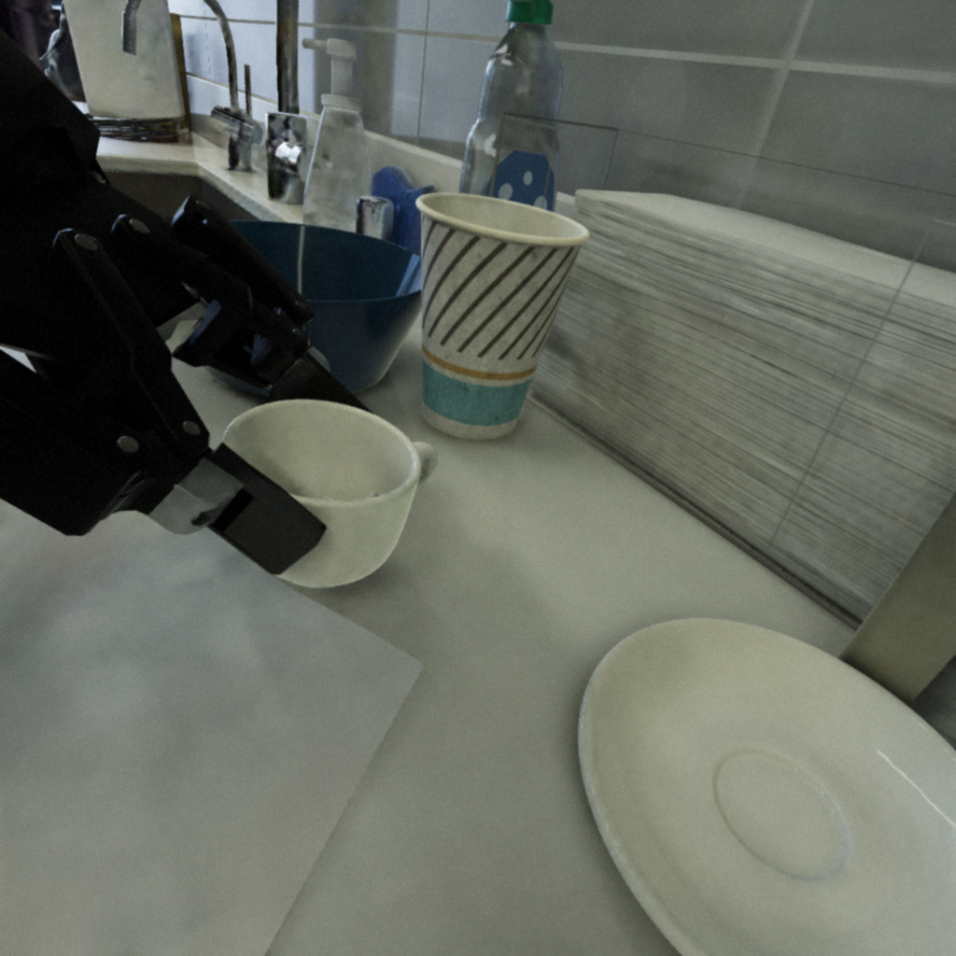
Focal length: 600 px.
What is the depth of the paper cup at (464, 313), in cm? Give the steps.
Real size: about 13.2 cm
Edge pixels: (424, 418), (509, 200)
Size in the image = sqrt((509 - 424)^2 + (418 - 200)^2) = 234 px
Depth = focal length * real size / size in the image = 600 * 13.2 / 234 = 33.8 cm
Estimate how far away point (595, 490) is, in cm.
31.7
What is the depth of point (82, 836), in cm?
14.8
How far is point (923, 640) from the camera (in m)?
0.19
